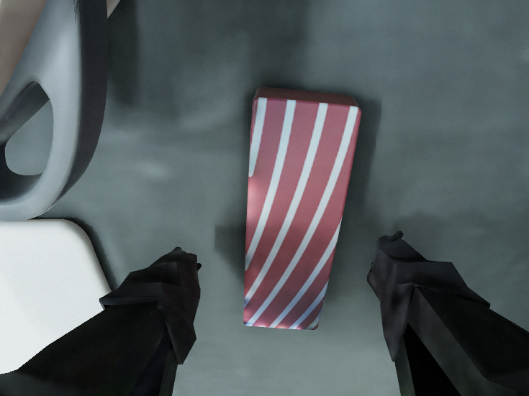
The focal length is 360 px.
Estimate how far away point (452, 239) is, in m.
0.114
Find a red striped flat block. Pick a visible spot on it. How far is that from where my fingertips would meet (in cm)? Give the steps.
Where the fingertips would meet: pixel (284, 260), depth ~ 10.4 cm
Red striped flat block: pixel (304, 153), depth ~ 8.5 cm
Ahead = object depth - fingertip depth = 8.5 - 10.4 = -1.9 cm
Right of the fingertips ~ 0.5 cm
Down from the fingertips ~ -2.9 cm
Total distance = sqrt(ahead**2 + right**2 + down**2) = sqrt((-1.9)**2 + 0.5**2 + (-2.9)**2) = 3.5 cm
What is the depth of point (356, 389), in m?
0.160
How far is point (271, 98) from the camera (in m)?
0.079
